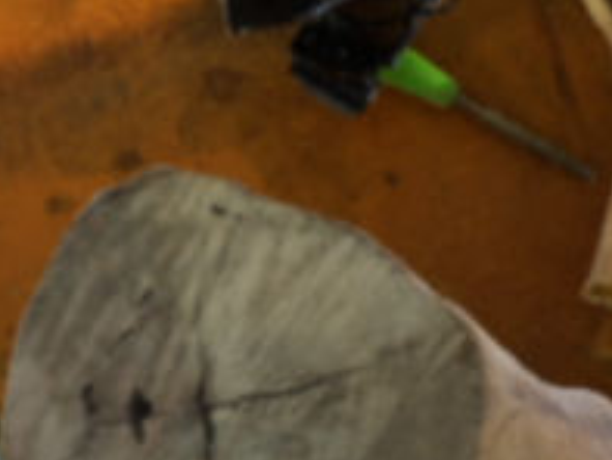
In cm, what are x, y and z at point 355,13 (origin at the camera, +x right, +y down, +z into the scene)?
(3.2, -14.1, 142.9)

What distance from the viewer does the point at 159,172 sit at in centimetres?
124.7

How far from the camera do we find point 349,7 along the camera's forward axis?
1423mm

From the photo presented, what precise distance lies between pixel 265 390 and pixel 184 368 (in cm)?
5.2

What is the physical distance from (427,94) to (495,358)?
1.513ft

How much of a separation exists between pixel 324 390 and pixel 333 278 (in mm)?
65

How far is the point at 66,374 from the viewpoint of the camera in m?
1.210

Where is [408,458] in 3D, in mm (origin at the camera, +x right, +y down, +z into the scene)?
(52, 116, 1112)

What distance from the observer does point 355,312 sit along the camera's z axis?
116.1 cm

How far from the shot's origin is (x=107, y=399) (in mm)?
1193

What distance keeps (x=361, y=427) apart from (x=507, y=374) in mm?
83

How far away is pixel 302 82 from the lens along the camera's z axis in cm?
153.6

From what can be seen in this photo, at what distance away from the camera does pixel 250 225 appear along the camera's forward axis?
1209 mm

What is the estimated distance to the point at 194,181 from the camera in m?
1.235
